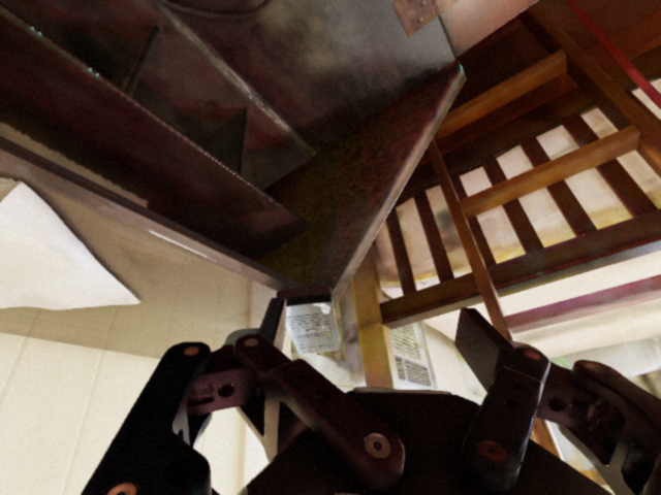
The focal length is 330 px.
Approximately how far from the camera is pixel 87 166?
322 millimetres

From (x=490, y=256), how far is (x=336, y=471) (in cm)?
80.0

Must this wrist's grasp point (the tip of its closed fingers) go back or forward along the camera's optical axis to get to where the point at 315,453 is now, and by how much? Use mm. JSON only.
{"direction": "back", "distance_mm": 97}

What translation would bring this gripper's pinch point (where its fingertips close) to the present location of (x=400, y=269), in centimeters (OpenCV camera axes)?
(17.2, 2.9, 72.7)

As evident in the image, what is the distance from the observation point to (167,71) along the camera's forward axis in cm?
37.9

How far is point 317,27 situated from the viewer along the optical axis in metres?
0.360

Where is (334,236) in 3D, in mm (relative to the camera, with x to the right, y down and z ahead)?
(4, -13, 406)

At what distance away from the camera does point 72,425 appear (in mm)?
381

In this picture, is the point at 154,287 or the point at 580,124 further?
the point at 580,124

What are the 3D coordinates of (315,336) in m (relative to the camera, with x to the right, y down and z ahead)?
(-0.017, 0.101, 0.368)

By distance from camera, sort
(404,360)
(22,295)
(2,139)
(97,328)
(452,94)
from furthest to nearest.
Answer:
(404,360) → (452,94) → (97,328) → (22,295) → (2,139)

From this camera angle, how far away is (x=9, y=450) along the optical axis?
0.334 m

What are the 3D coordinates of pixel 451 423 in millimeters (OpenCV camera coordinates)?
(32, 47, 87)

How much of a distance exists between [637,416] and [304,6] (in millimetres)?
407

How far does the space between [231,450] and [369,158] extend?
502 mm

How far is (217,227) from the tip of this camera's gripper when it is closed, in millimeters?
299

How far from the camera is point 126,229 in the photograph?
0.224 m

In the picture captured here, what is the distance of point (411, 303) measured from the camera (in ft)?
2.744

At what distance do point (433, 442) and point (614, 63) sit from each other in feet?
4.248

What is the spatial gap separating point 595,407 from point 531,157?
86.0cm

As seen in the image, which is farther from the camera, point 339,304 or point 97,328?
point 339,304

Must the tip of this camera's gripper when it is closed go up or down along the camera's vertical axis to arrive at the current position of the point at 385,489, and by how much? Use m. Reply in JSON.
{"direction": "down", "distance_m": 0.017}

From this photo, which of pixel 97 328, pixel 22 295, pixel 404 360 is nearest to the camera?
pixel 22 295

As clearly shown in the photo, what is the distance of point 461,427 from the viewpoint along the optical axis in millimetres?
85

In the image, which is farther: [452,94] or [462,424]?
[452,94]

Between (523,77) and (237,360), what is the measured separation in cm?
100.6

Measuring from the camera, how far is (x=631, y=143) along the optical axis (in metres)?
0.652
